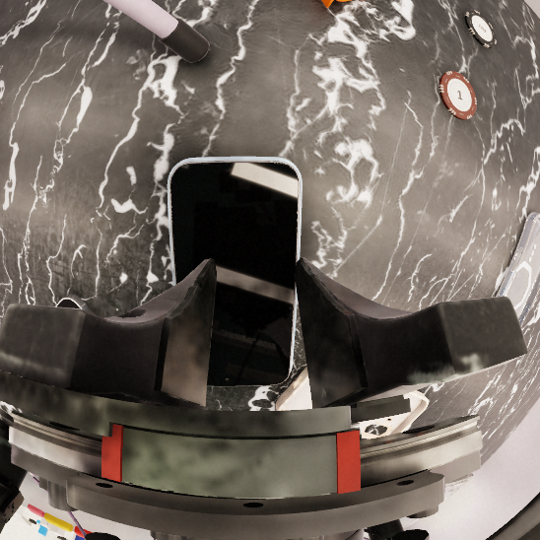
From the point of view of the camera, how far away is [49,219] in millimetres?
148

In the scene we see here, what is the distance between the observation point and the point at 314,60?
0.441ft

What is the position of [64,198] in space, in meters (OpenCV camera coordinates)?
(-0.139, -0.048, 0.145)

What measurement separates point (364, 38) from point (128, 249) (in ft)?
0.694

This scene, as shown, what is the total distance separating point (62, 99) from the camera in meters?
0.122

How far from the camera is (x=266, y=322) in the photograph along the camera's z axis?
16.6 centimetres

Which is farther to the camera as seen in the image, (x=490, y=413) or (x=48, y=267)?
(x=490, y=413)

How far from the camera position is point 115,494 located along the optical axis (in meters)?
0.022

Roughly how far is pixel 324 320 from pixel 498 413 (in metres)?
0.446

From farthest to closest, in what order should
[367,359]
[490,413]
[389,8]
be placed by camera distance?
1. [490,413]
2. [389,8]
3. [367,359]

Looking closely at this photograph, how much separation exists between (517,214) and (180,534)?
30.3 centimetres

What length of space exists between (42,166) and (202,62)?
12.9 centimetres

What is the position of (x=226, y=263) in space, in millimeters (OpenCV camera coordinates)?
(-24, -4, 152)

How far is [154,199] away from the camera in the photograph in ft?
0.504

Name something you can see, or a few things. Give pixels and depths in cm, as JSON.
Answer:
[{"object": "small black-white disc", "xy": [478, 39], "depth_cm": 12.4}, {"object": "small reddish white disc", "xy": [462, 104], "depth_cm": 14.4}, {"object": "pale lilac music stand", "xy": [176, 40], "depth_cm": 10.3}, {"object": "clear phone case", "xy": [532, 262], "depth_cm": 19.7}]

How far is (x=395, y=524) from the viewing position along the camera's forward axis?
0.947ft

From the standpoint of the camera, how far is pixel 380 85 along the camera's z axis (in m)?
0.142

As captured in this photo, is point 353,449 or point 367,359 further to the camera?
point 367,359
